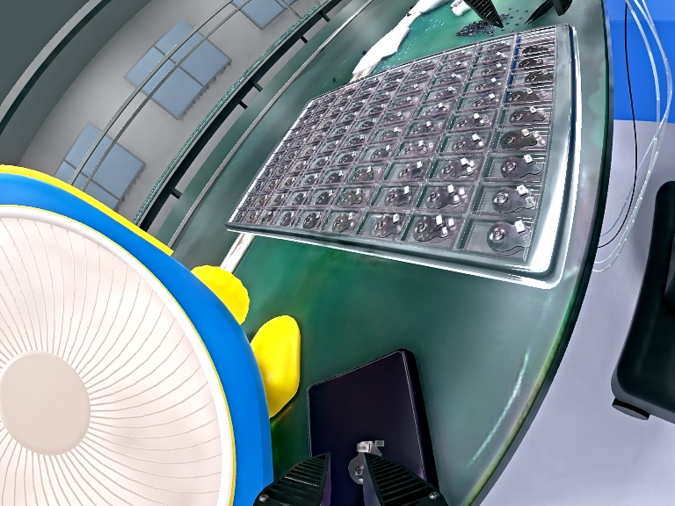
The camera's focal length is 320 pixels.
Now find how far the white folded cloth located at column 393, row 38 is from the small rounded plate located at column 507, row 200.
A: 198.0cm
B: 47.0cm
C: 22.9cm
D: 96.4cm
B
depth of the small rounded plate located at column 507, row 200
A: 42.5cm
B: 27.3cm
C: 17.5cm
C
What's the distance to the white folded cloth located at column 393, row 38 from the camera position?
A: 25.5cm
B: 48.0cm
B
